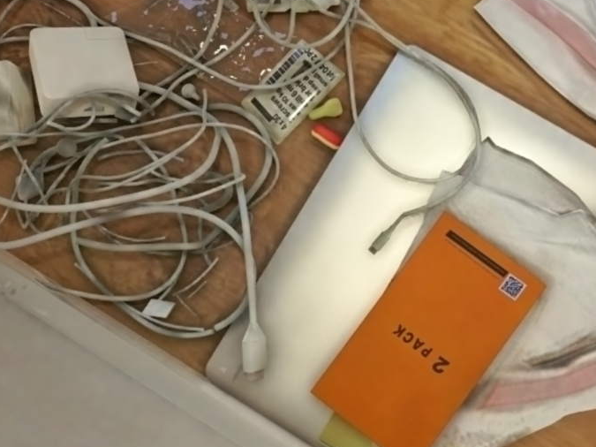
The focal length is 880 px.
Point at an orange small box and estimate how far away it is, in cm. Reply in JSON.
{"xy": [441, 298], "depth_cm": 66.5}
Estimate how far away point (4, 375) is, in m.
0.482
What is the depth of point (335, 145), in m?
0.710
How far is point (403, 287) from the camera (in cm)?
66.7
